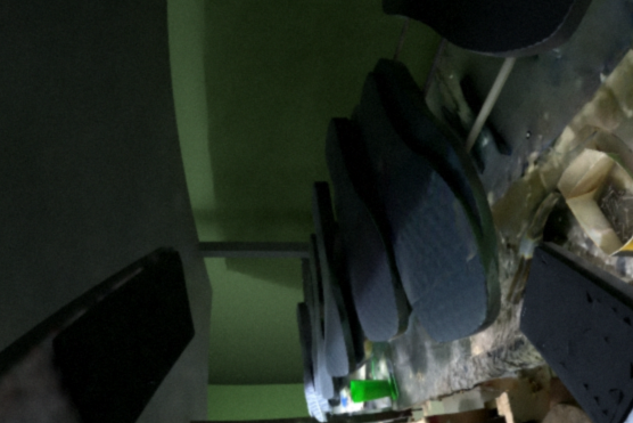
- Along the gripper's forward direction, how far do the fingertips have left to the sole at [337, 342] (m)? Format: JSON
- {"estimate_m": 0.224}
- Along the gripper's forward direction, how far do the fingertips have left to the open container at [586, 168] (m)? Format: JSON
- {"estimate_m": 0.194}
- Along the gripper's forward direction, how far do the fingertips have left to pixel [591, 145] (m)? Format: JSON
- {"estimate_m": 0.250}
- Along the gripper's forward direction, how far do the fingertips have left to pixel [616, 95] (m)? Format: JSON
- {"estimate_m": 0.219}
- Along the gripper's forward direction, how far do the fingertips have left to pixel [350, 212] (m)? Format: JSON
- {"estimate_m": 0.251}
